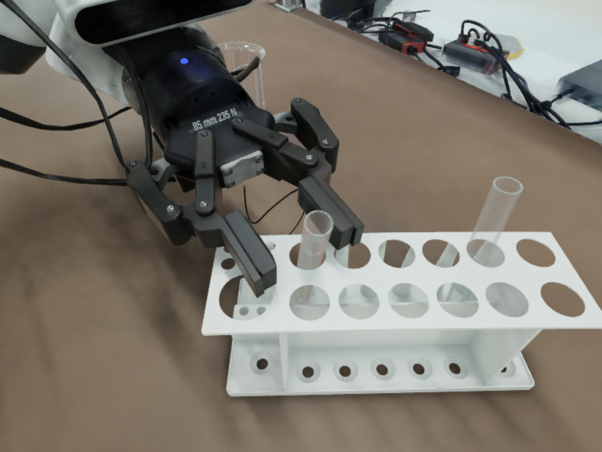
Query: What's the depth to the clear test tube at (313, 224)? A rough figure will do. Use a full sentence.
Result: The clear test tube at (313, 224) appears at a camera distance of 20 cm.
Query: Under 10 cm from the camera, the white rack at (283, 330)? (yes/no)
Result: No
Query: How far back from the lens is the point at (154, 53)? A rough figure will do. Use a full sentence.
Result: Seen from the camera, the point at (154, 53) lies at a depth of 26 cm.
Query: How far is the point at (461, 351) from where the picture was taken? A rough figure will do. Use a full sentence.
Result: The picture puts the point at (461, 351) at a depth of 28 cm.
